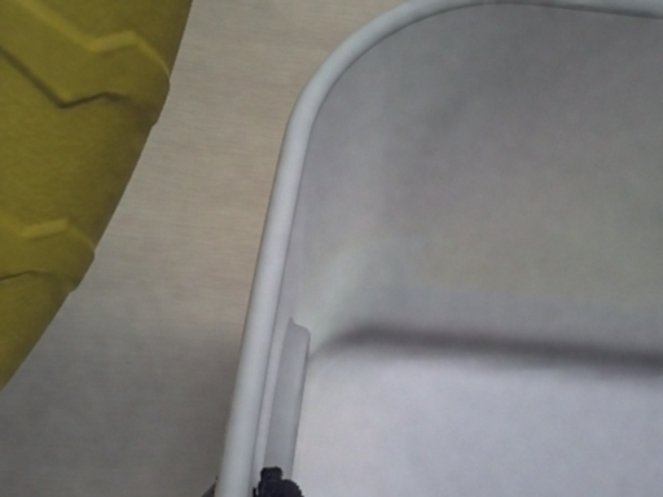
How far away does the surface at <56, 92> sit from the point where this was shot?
The camera is separated from the surface at <56, 92> by 0.081 m.

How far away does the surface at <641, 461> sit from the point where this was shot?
The camera is separated from the surface at <641, 461> by 0.227 m.

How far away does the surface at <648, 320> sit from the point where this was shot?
The camera is separated from the surface at <648, 320> by 0.219 m.

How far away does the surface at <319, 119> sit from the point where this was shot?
The camera is separated from the surface at <319, 119> by 0.105 m.

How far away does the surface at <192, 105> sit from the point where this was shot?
The camera is separated from the surface at <192, 105> by 0.268 m.

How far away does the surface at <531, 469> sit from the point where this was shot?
The camera is separated from the surface at <531, 469> by 0.222 m.

